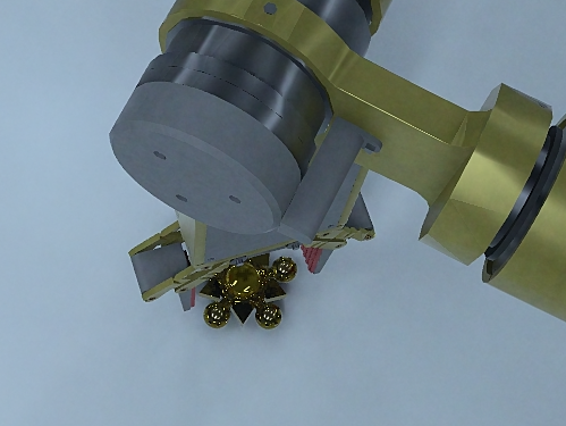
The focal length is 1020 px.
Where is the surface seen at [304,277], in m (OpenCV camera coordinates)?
(0.015, 0.045, 0.711)

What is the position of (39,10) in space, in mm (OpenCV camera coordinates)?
(-180, -149, 770)

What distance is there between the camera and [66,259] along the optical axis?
70.0 centimetres

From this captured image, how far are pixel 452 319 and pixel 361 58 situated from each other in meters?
0.404

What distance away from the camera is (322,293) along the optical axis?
2.321 ft

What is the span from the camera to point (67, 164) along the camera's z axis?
2.382 ft

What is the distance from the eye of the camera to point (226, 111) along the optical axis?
31.2 cm

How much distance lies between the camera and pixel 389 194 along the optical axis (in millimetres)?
740

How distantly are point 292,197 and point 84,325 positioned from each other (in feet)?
1.257

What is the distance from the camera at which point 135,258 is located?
0.615 meters

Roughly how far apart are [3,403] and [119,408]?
0.075 m

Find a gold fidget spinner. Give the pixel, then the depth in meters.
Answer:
[241, 281], 0.693 meters

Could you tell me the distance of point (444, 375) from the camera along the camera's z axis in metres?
0.693

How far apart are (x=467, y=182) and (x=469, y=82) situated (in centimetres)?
47.3

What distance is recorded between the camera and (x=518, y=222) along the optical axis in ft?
1.076
